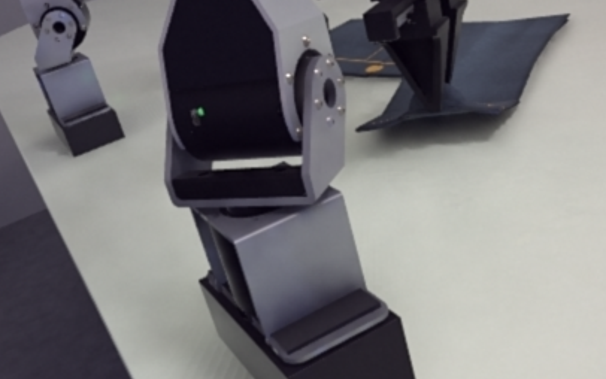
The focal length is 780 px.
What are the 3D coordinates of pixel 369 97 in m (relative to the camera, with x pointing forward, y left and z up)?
(0.791, -0.067, 0.093)

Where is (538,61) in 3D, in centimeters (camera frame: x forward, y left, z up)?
(75.8, -22.7, 12.3)

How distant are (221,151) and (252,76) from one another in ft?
0.149

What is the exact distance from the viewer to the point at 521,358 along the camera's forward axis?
1.247 ft

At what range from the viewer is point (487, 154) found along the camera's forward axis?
0.600m

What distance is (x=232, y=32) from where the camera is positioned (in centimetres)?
34.9

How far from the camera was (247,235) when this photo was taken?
0.349 m

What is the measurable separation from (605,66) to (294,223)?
45.8 centimetres

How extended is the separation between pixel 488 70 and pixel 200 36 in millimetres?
448

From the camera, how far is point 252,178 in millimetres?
358

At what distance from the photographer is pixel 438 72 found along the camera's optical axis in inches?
23.26

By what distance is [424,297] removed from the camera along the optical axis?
44.8 centimetres

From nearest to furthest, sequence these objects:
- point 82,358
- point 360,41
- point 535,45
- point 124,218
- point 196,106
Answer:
point 196,106 → point 124,218 → point 535,45 → point 360,41 → point 82,358

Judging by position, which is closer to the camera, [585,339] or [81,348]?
[585,339]

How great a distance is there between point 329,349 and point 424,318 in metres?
0.093

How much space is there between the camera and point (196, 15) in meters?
0.356

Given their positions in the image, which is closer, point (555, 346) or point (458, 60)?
point (555, 346)

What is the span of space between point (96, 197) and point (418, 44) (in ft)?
1.110

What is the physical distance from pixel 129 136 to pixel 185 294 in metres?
0.405

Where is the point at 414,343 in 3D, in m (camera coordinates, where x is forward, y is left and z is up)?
(0.412, -0.059, -0.082)

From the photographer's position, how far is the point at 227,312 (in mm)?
408

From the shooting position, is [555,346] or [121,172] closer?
[555,346]

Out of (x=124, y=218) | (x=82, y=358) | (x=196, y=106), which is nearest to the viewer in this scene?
(x=196, y=106)
